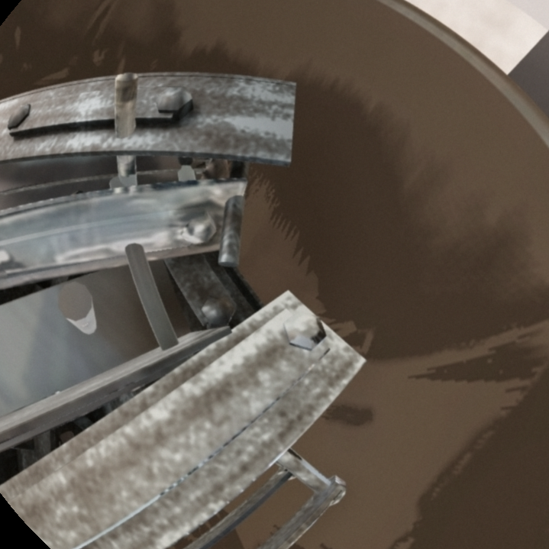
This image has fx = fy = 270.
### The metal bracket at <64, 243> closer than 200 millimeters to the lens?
yes

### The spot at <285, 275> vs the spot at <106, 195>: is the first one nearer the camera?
no

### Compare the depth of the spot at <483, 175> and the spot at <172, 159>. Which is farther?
spot at <172, 159>

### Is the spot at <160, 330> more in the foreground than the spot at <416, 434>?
no

